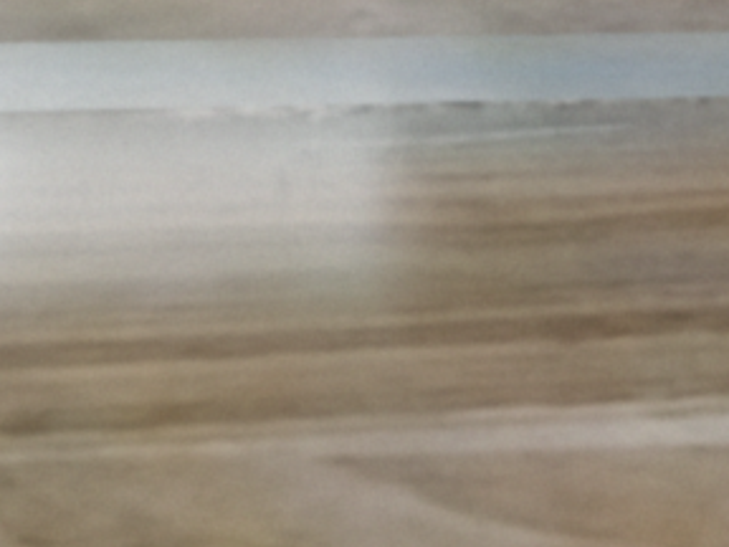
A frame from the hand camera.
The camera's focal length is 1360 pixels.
distance from pixel (267, 231) to pixel (484, 246)?
a) 73 millimetres
b) 18 millimetres
c) 147 millimetres
d) 36 millimetres
d
Tell me how far into the scene pixel (36, 176) sits, measured from the camera.
a) 72 millimetres
b) 236 millimetres
c) 159 millimetres
d) 107 millimetres
b
What's the distance between pixel (18, 322) and pixel (239, 345)?
a) 35 millimetres
b) 59 millimetres
a
